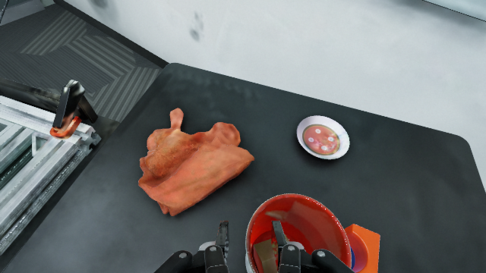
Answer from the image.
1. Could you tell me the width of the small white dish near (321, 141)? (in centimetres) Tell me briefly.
8.7 cm
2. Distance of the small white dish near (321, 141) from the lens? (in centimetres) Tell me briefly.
Estimated at 39.3 cm.
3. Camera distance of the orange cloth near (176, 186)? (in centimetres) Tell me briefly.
Looks like 30.9 cm.
